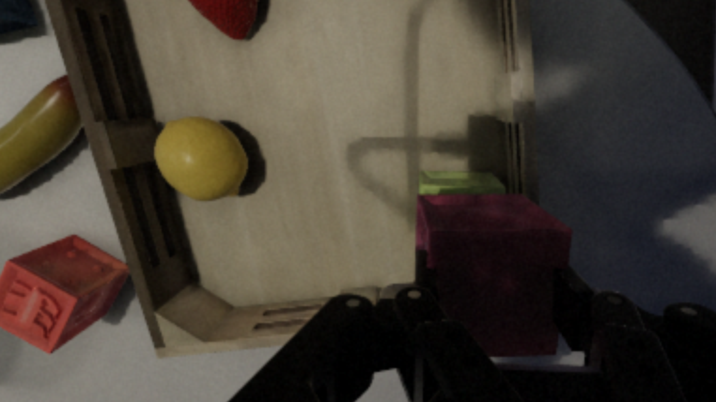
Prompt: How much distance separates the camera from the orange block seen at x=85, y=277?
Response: 29.2 cm.

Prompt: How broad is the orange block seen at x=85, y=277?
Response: 8.4 cm.

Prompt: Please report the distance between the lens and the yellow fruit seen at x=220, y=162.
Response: 25.2 cm.

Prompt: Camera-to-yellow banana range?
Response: 26.6 cm.

